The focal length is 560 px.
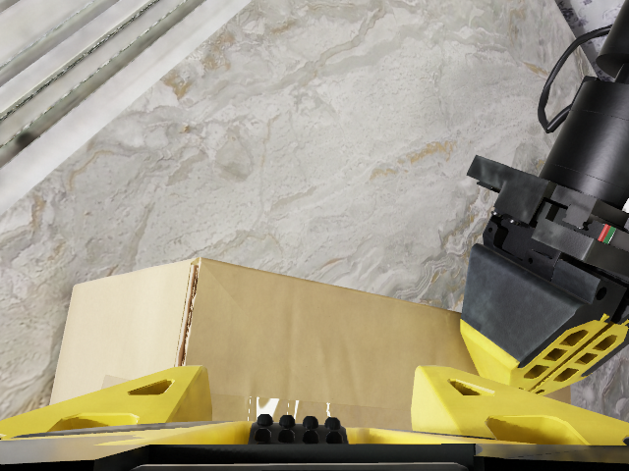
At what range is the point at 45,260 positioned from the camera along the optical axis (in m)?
0.311

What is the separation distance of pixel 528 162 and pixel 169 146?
41.2 cm

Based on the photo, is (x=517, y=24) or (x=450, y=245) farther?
(x=517, y=24)

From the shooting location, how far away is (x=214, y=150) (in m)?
0.385

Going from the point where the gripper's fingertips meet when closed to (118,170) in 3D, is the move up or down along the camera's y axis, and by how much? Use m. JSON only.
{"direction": "up", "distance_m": 0.067}

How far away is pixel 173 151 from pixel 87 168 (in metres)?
0.056

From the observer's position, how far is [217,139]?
0.387 metres

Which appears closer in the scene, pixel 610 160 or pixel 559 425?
pixel 559 425

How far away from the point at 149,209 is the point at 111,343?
13.2 cm

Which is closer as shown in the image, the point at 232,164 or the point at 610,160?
the point at 610,160

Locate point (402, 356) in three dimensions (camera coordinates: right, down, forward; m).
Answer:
(0.037, 0.051, 0.236)

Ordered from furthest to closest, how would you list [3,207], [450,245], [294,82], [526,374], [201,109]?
[450,245], [294,82], [201,109], [3,207], [526,374]

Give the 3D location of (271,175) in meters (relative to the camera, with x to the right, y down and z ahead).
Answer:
(-0.031, -0.044, 0.410)

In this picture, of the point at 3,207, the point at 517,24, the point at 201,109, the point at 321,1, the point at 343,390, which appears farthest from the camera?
the point at 517,24

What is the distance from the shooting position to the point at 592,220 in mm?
200

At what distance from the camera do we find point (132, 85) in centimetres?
37.3

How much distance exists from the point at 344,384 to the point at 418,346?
4.3 cm

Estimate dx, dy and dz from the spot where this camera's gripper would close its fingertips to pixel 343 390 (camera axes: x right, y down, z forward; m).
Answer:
(0.011, 0.031, 0.113)

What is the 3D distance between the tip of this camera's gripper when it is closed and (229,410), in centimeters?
9.3

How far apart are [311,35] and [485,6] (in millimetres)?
258

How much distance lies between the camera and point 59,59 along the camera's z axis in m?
0.331

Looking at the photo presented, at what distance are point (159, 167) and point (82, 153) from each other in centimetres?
4.7

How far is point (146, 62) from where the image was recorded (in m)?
0.382

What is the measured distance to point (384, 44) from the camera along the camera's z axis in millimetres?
503

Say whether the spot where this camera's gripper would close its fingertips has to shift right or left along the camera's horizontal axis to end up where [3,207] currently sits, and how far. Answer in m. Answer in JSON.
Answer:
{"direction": "left", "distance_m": 0.175}

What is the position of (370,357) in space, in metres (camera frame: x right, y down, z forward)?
(0.022, 0.049, 0.225)

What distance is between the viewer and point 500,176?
0.227 metres
